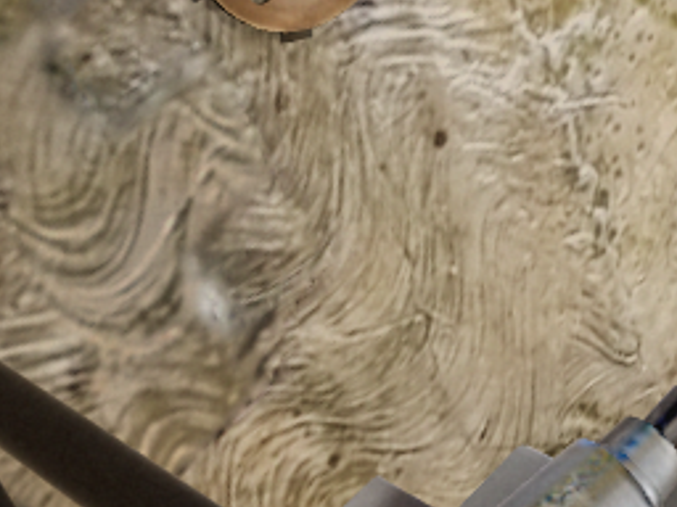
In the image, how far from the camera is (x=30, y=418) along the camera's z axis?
1.366ft

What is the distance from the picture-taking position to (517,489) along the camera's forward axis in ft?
1.264

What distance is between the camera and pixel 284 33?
60.8cm

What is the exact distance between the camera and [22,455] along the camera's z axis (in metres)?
0.416

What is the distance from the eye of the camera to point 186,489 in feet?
1.244
